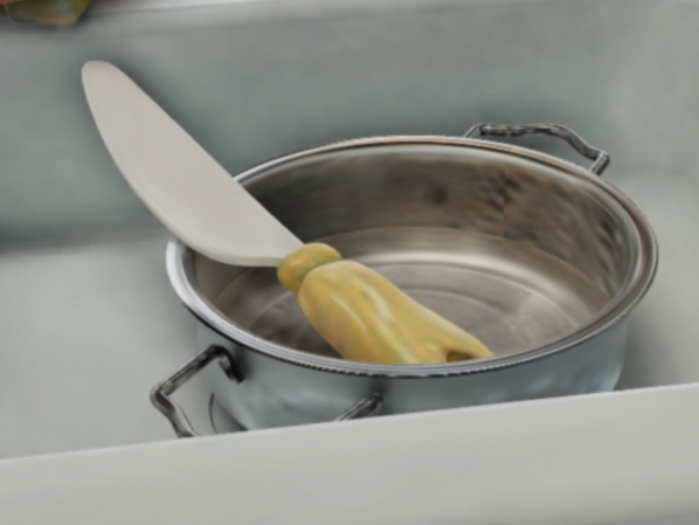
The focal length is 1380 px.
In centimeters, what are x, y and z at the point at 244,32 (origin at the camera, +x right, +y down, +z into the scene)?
(-2.6, -5.6, 33.6)

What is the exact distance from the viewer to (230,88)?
1.122 ft

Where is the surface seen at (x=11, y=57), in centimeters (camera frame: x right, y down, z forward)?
(-8.1, -4.9, 33.1)

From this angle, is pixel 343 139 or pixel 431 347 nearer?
pixel 431 347

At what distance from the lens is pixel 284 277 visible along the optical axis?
28.4 centimetres

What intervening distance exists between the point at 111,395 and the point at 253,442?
0.380 feet

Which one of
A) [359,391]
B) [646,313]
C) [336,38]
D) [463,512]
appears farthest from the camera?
[336,38]

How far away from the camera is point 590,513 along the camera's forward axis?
17.1 centimetres

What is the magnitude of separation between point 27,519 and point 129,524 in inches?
0.51

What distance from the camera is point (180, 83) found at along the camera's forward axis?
340 millimetres

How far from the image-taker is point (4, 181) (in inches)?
13.58

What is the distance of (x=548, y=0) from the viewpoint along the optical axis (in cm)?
34.4

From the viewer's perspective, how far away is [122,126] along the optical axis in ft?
1.015

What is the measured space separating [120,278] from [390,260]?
0.216ft

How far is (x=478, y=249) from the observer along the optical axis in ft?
1.095

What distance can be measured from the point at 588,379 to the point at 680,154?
0.348 feet

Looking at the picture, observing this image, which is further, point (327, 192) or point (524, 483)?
point (327, 192)

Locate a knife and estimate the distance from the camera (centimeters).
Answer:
[189, 193], 29.7 centimeters
